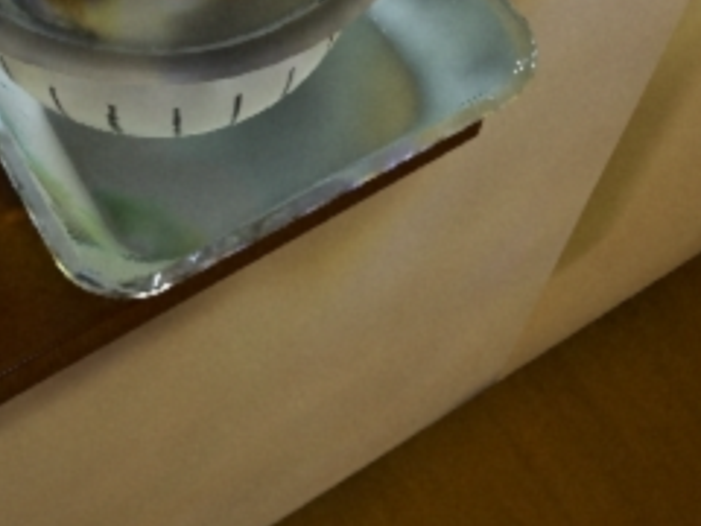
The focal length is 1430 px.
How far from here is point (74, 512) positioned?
1221mm

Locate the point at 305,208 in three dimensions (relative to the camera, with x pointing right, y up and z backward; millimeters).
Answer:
(-21, 26, -680)

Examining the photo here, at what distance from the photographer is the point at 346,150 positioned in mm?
774

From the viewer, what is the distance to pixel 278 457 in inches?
58.63

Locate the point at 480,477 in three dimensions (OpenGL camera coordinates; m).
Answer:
(0.161, -0.266, -1.801)

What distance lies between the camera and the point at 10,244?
29.02 inches

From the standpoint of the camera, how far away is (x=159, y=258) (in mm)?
737

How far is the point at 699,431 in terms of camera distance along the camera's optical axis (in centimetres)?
185.2

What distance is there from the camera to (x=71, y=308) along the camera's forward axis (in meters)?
0.73

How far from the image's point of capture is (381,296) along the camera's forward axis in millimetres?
1232

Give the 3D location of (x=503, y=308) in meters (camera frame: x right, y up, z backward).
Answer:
(0.164, -0.048, -1.538)

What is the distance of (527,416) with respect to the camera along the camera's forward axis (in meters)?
1.84
